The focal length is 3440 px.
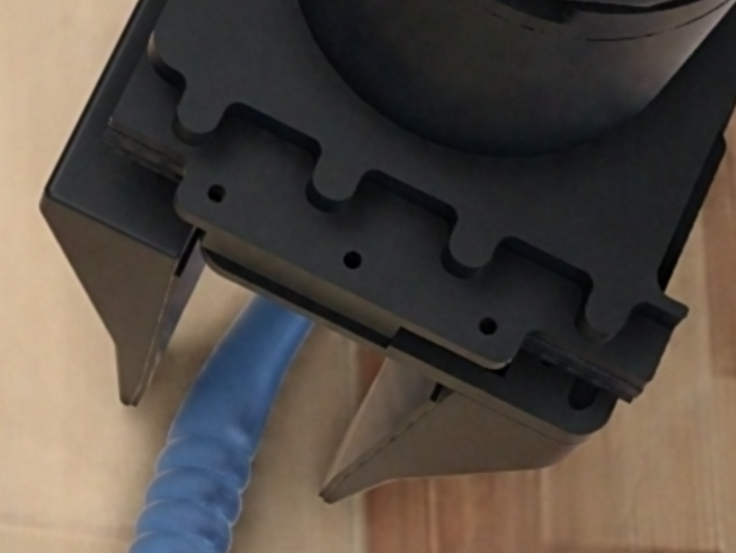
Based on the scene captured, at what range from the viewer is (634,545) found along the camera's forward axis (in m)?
0.556

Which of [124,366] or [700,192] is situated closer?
[700,192]

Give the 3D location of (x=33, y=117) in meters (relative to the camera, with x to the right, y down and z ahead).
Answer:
(-0.055, -0.026, 0.561)

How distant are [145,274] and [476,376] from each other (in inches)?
1.97

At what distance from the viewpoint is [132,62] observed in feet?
1.564

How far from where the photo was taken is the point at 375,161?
0.454 meters

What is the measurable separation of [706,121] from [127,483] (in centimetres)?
12.3

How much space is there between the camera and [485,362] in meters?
0.457

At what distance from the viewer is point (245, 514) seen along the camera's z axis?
1.776 ft

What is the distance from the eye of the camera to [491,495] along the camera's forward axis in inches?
21.77

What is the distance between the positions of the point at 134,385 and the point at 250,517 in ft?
0.097

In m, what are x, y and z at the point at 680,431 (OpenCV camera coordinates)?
(0.051, 0.025, 0.566)

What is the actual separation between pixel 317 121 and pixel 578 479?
0.405ft

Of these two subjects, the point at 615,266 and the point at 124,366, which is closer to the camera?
the point at 615,266

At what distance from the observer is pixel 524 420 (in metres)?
0.470

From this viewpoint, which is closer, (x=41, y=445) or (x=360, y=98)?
(x=360, y=98)

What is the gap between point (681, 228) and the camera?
47.9 centimetres
